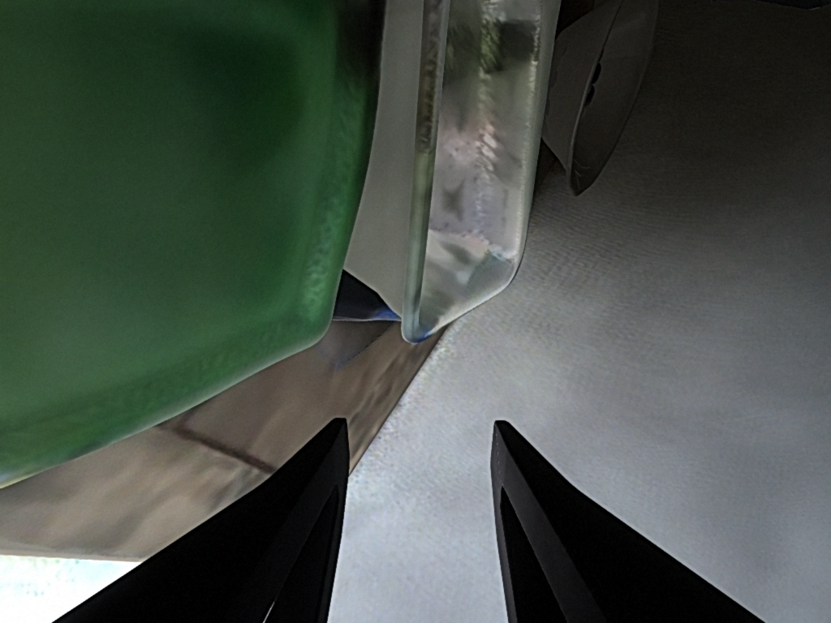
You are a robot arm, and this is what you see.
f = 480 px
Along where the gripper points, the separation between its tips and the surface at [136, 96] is 2.4 cm.
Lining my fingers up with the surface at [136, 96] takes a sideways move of 6.1 cm to the left.
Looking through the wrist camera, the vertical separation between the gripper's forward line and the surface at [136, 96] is 7.3 cm up.
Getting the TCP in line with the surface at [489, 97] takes 4.0 cm to the right and 6.1 cm up.
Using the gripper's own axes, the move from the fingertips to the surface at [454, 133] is 2.0 cm to the right, 3.8 cm up and 25.1 cm forward.
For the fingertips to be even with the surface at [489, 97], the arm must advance 23.9 cm.
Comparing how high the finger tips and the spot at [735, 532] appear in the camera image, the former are higher.
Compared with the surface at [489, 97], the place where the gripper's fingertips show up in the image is lower.
